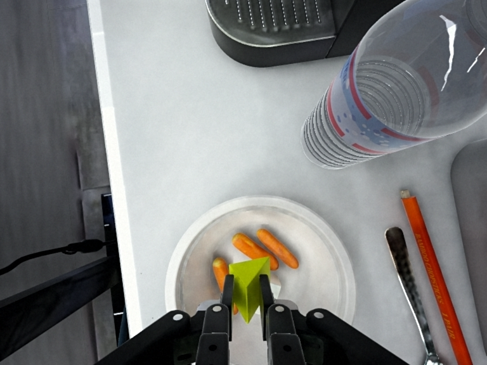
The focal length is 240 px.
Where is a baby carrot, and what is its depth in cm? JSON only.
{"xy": [241, 241], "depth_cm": 23.4}
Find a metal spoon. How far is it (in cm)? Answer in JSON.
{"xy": [396, 243], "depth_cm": 24.6}
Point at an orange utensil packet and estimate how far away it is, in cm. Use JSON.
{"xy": [439, 282], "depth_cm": 23.1}
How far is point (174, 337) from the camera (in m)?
0.106
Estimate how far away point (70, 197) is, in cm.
112.0
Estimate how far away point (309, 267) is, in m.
0.239
